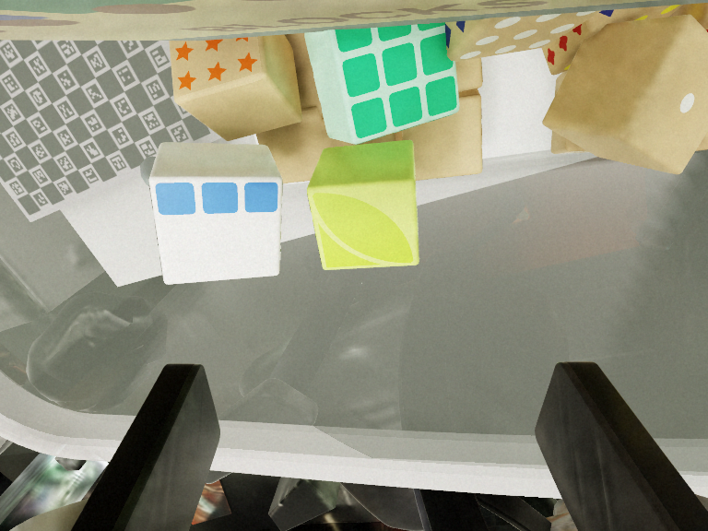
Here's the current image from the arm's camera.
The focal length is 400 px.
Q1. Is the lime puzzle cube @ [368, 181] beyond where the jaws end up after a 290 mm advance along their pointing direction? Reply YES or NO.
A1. NO

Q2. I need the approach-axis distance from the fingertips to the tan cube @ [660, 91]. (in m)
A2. 0.13 m along the approach axis.

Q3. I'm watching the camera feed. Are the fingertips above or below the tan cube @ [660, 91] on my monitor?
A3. In the picture, the fingertips are below the tan cube @ [660, 91].

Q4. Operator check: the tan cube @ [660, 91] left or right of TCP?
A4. From what I can see, right.

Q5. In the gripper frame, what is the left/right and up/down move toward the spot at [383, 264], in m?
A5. To line the gripper up with the spot at [383, 264] in its own frame, it should move 0.01 m to the right and 0.05 m down.

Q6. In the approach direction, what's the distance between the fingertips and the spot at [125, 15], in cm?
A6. The spot at [125, 15]: 4 cm.

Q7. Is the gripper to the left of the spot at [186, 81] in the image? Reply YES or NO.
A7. NO

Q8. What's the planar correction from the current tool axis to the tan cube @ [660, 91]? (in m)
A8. The gripper should go 0.13 m to the right and 0.04 m up.

